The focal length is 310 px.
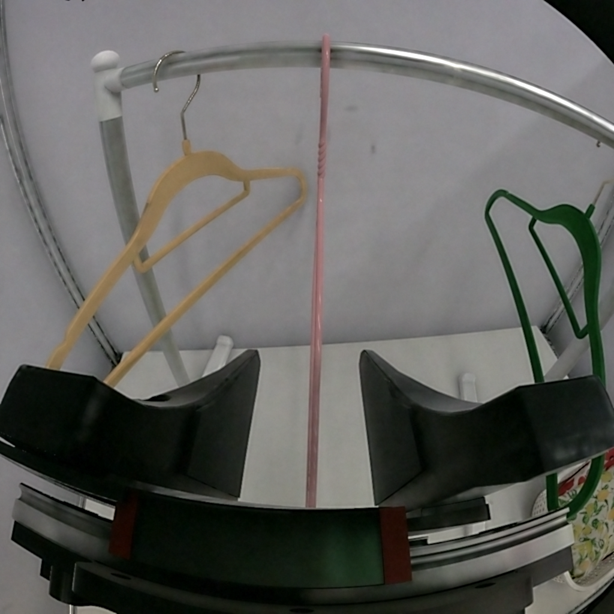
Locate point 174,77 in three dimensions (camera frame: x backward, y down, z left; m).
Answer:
(-0.165, -0.164, 0.095)

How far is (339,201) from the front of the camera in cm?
46.7

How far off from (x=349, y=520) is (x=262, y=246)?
1.674 feet

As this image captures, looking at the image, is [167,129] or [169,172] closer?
[169,172]

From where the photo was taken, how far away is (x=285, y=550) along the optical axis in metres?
0.02

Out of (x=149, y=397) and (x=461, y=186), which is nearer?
(x=461, y=186)

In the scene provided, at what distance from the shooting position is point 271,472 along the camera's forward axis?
466 mm

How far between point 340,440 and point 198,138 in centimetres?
53.5

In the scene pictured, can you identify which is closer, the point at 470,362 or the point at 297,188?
the point at 297,188

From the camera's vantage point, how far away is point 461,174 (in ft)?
1.44

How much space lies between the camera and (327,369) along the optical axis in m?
0.62

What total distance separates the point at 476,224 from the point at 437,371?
0.31m

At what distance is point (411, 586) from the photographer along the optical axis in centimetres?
2.3

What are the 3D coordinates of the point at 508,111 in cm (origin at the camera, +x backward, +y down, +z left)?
(-35.4, -31.4, -32.3)

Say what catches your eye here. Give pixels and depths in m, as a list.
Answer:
- yellow hanger (192, 160): 0.218 m
- clothes rack (360, 61): 0.141 m
- pink hanger (316, 375): 0.170 m
- green hanger (583, 220): 0.176 m

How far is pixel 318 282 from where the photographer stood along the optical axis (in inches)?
7.28

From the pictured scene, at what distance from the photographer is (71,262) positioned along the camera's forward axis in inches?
19.12

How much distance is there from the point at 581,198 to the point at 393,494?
0.75 meters
